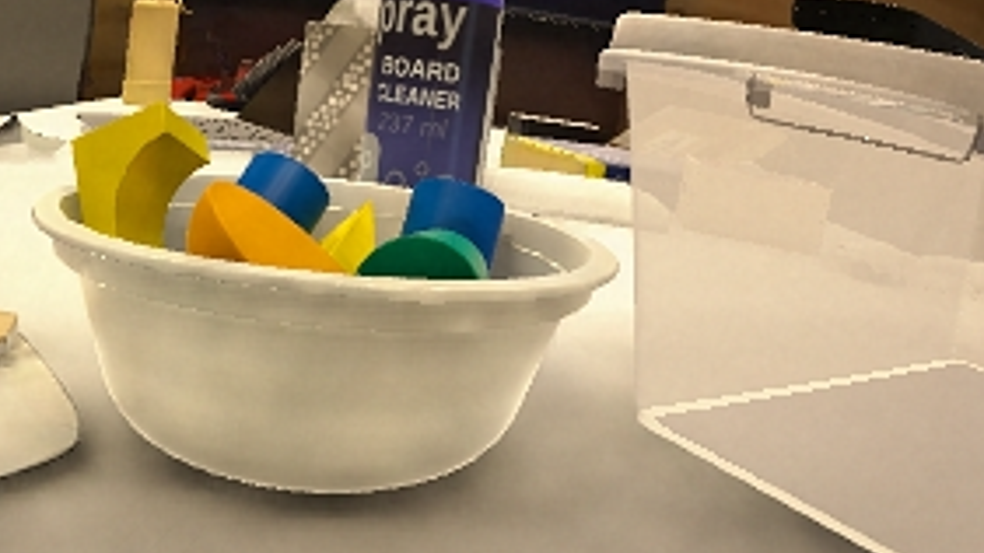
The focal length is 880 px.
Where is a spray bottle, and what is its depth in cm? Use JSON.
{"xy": [456, 12], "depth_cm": 32.4}
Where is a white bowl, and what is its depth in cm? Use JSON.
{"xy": [397, 386], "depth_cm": 18.1}
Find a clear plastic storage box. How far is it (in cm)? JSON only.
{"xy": [817, 250], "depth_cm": 20.5}
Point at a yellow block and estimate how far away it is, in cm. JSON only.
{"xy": [131, 155], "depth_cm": 21.4}
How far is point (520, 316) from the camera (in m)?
0.181
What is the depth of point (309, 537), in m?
0.187
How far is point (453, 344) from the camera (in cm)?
18.1
